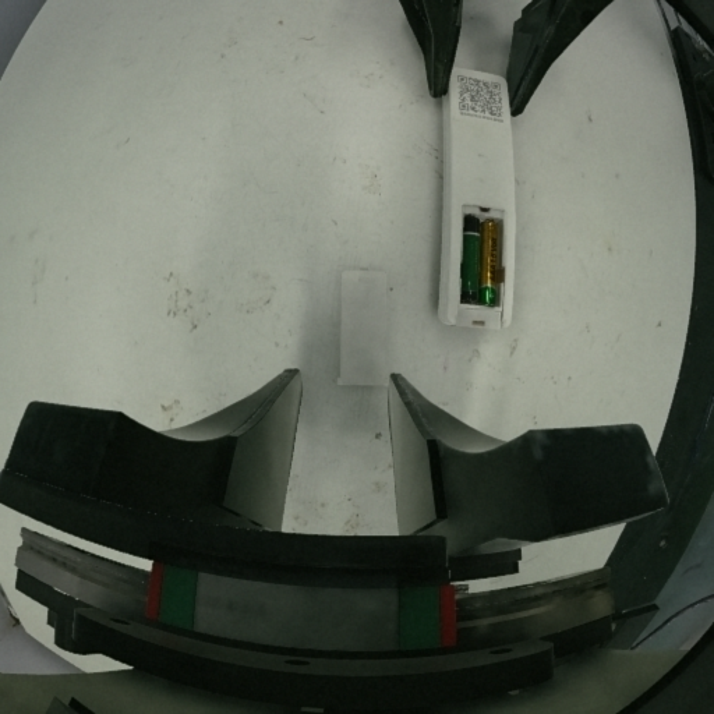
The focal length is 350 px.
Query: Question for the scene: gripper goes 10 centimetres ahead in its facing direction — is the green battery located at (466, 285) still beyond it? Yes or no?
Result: No
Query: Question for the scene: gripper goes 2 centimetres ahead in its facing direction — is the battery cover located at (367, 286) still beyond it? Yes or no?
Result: Yes
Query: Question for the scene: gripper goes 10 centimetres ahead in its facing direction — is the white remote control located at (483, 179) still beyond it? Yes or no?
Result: No
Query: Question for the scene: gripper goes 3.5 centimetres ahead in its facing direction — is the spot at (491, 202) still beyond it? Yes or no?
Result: Yes
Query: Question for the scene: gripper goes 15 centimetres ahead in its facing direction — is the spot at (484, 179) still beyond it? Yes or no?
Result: No
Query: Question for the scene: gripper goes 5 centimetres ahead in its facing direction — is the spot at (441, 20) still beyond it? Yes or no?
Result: Yes
